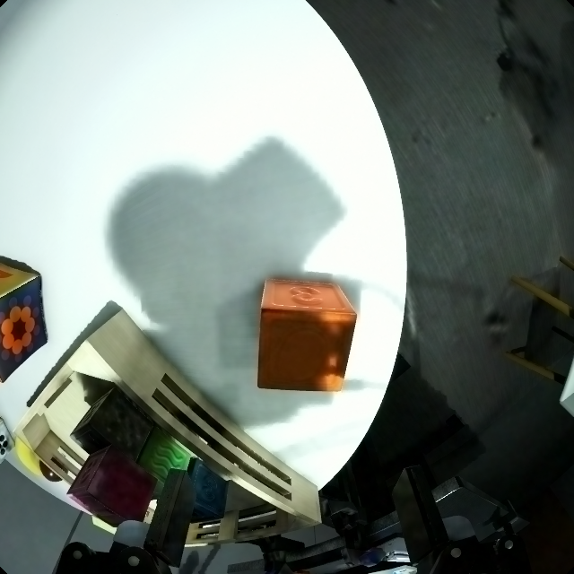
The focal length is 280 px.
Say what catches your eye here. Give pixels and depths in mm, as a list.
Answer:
- dark grey block (120,423): 197 mm
- wooden tray (257,470): 216 mm
- orange block (303,347): 150 mm
- pink block (109,495): 138 mm

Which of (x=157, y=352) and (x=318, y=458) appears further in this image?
(x=318, y=458)

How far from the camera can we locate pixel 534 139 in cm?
76.0

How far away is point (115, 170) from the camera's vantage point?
0.17 meters

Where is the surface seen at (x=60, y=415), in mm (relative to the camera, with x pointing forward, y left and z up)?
(237, 284, -161)

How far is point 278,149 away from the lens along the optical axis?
6.56 inches

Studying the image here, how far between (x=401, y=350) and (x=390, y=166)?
3.378 ft

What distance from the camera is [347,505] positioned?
0.35m

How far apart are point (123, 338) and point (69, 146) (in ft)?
0.54

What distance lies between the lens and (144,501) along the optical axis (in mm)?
159

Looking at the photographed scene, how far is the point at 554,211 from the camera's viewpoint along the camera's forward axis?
86.2cm

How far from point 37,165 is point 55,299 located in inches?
4.96

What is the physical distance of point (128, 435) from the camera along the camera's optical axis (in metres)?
0.20

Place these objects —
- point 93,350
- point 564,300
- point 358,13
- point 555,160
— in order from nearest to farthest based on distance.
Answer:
point 93,350
point 358,13
point 555,160
point 564,300

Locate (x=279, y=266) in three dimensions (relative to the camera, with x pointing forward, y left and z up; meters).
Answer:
(0.192, 0.005, 0.014)

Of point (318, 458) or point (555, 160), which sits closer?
point (318, 458)

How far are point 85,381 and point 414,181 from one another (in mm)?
1018

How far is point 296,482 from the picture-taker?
0.817ft
